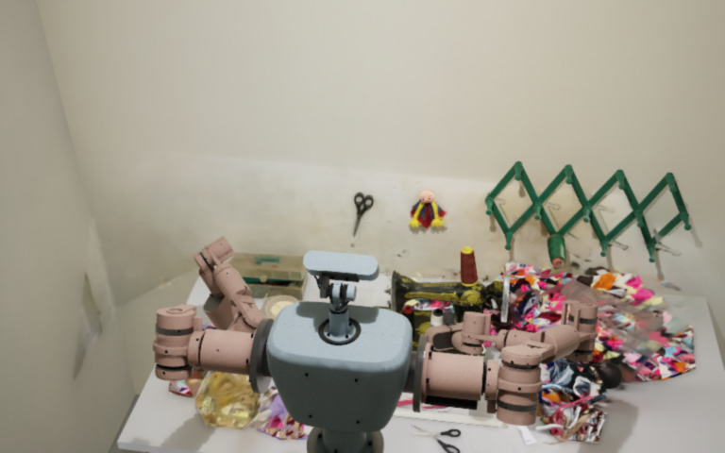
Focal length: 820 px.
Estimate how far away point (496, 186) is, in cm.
269.0
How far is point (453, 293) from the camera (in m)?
2.49
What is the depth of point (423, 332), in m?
2.60
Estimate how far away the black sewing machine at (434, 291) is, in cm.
247.3
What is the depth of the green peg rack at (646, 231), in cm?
259.6
